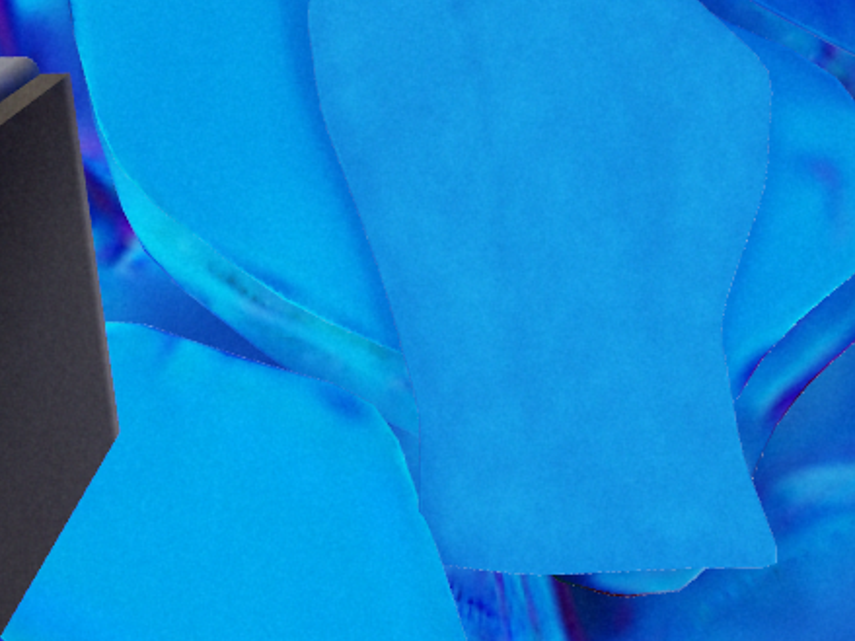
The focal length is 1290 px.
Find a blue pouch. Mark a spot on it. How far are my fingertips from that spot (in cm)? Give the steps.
Where the fingertips would meet: at (550, 249), depth ≈ 9.4 cm
Blue pouch: at (466, 37), depth ≈ 16.9 cm
Ahead = object depth - fingertip depth = 16.9 - 9.4 = 7.5 cm
Right of the fingertips ≈ -1.0 cm
Down from the fingertips ≈ -2.3 cm
Distance = √(ahead² + right² + down²) = √(7.5² + (-1.0)² + (-2.3)²) = 7.9 cm
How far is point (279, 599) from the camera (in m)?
0.162
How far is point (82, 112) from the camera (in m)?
0.187
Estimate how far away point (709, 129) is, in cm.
16.8
